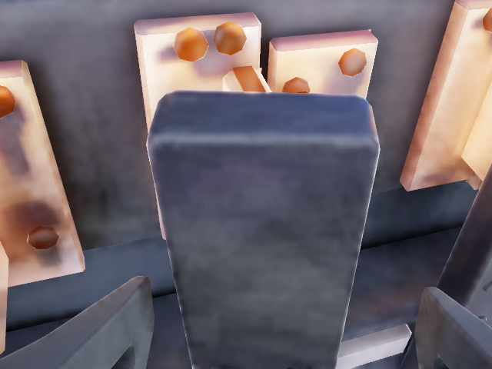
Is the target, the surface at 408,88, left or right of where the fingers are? Right
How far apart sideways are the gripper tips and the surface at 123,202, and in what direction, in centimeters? Left by 3.9 centimeters
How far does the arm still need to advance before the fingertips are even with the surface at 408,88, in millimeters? 37 millimeters
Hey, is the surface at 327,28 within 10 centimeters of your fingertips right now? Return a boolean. True
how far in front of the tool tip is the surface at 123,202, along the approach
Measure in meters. 0.017 meters
